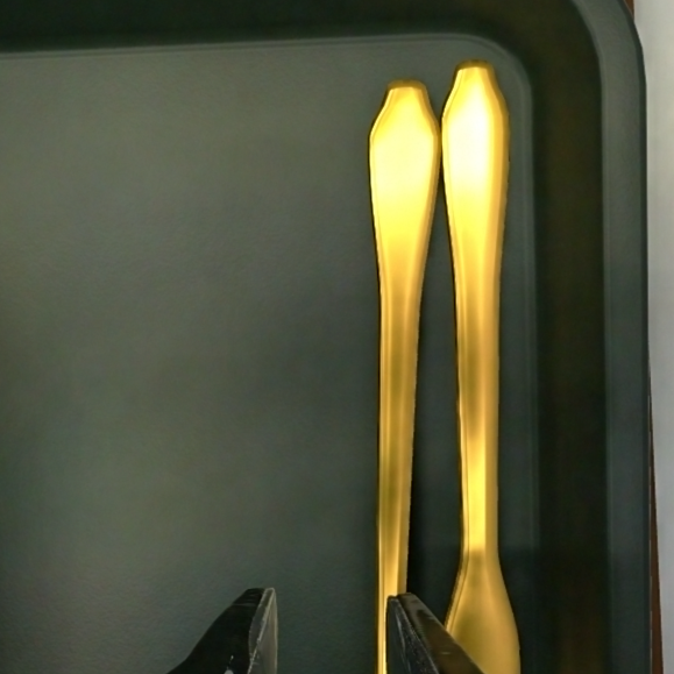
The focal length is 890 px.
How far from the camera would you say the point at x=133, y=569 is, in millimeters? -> The camera is 183mm from the point at x=133, y=569.
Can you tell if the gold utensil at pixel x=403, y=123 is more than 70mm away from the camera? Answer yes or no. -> yes
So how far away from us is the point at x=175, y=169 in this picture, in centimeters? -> The depth is 17.7cm.
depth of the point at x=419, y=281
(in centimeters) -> I'd estimate 17.5cm.
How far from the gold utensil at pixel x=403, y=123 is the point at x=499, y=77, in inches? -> approx 0.8in
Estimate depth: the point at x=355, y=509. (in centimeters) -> Roughly 18.1cm from the viewpoint.
